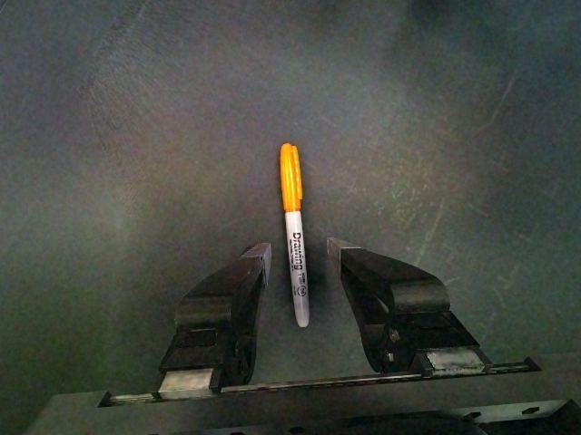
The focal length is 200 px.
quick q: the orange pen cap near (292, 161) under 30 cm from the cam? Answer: yes
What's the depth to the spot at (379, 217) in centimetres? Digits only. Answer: 16.2
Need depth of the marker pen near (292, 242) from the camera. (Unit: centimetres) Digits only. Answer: 14.8
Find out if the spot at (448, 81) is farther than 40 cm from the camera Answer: no
